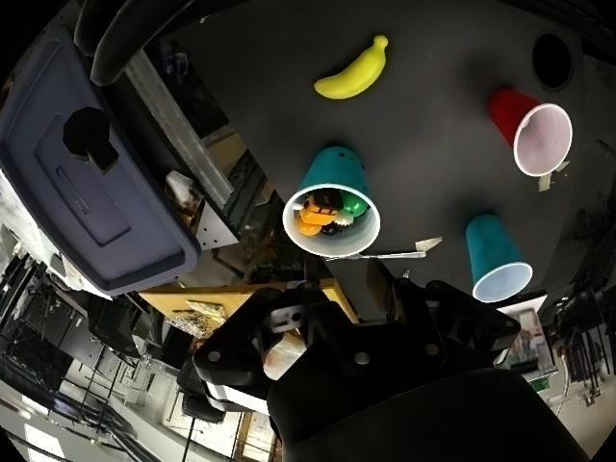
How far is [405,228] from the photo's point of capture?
0.383 meters

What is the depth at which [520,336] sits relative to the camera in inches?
23.62

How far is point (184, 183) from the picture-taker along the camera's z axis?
10.21 inches

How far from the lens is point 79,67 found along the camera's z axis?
131mm

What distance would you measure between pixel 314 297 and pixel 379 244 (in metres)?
0.329

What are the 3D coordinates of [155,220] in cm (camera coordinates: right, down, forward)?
(-18.6, -1.2, 26.7)

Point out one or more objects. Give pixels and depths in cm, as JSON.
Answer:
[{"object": "yellow toy banana", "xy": [369, 74], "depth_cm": 21.0}, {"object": "red cup", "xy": [537, 141], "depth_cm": 18.3}, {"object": "empty blue cup", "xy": [498, 278], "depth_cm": 31.5}, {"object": "fork", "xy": [384, 256], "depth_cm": 42.6}]

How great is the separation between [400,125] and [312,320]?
0.852ft

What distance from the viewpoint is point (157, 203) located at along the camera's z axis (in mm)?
232

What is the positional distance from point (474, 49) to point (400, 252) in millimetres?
340

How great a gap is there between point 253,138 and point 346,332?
0.957ft

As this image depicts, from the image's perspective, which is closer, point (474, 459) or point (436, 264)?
point (474, 459)

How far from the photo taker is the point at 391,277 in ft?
0.445

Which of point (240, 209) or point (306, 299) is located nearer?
point (306, 299)

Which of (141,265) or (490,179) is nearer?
(490,179)

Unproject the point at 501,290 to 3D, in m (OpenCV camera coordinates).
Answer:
(0.302, 0.092, 0.302)

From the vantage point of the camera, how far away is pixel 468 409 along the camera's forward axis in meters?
0.029

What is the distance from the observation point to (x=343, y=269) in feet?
1.578
